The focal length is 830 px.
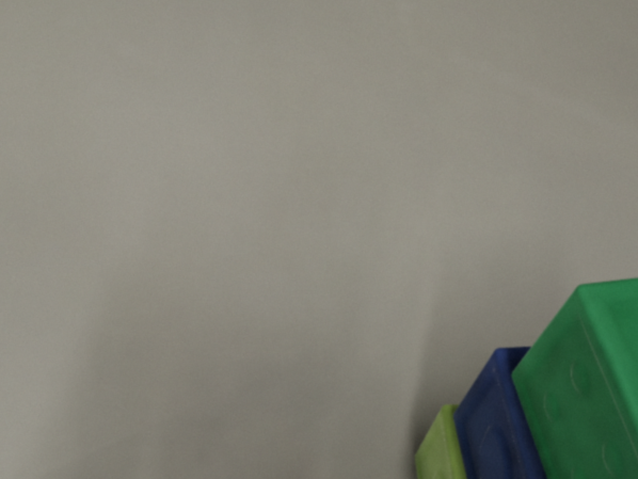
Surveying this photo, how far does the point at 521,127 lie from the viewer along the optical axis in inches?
17.45

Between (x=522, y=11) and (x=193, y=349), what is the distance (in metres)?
0.285

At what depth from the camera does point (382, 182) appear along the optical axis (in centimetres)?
41.5

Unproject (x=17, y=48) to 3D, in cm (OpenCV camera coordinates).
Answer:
(-16.7, -10.6, 44.1)

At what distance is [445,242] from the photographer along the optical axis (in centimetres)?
39.9

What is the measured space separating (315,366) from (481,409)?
0.340ft

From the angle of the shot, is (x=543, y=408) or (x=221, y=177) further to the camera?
(x=221, y=177)

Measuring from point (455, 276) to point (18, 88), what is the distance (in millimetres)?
245

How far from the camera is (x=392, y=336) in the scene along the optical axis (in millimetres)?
369

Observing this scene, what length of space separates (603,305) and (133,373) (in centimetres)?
21.0

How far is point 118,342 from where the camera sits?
35.3 centimetres

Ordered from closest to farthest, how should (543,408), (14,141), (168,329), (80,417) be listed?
(543,408) < (80,417) < (168,329) < (14,141)

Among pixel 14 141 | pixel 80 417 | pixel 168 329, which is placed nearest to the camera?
pixel 80 417

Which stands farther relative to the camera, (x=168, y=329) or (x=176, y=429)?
(x=168, y=329)

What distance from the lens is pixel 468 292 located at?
0.385 m

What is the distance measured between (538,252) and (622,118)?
0.340ft

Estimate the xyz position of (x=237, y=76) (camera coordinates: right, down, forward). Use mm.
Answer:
(-44, -89, 445)

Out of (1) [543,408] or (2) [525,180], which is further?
(2) [525,180]

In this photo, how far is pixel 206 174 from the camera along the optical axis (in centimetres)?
40.7

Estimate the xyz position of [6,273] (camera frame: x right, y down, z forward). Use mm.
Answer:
(-142, 16, 366)

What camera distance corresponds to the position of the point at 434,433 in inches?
12.09

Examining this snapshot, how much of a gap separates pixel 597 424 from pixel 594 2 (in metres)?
0.366

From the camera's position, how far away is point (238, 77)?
44.4 cm
